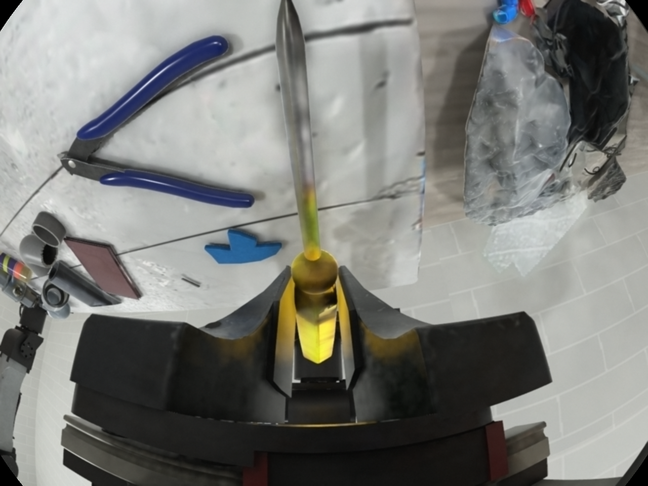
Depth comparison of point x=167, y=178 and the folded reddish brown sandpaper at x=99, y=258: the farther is the folded reddish brown sandpaper at x=99, y=258.
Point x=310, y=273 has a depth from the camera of 0.114 metres.
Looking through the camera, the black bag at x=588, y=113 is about 0.211 metres away.
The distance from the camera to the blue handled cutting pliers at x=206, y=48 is 0.066 metres.
